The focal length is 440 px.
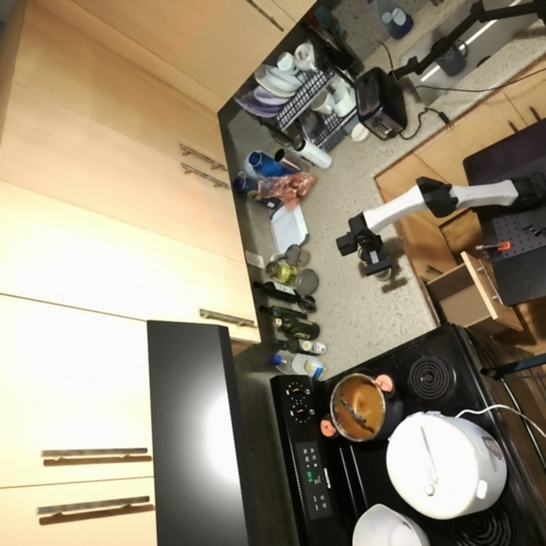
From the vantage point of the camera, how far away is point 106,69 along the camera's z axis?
1518 mm

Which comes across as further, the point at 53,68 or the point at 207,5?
the point at 207,5

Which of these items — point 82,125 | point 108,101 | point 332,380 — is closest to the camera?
point 82,125

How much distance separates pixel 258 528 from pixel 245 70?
161.2 cm

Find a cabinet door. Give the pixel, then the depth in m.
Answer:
(127,97), 1.517 m

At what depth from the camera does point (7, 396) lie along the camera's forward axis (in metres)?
0.80

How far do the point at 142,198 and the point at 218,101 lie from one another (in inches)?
30.39

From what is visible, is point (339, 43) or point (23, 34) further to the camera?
point (339, 43)

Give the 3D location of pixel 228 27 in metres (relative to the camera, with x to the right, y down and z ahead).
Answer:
(-0.165, -0.906, 1.620)

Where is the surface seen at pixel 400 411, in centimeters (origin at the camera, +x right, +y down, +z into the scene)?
(43.8, 47.8, 150.8)

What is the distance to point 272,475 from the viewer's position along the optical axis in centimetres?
152.7

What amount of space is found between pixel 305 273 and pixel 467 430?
1056 mm

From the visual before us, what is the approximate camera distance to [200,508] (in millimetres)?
882

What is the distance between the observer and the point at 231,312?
4.388 feet

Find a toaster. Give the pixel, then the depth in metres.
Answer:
(385, 113), 1.801 metres

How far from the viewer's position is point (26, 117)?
1.16 meters

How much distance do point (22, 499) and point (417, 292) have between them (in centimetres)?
138.5

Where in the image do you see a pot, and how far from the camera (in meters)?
[385, 386], 1.440 meters

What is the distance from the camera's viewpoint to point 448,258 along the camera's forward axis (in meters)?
2.31

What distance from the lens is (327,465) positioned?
1533 mm

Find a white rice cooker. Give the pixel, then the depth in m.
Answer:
(441,485), 1.145 m
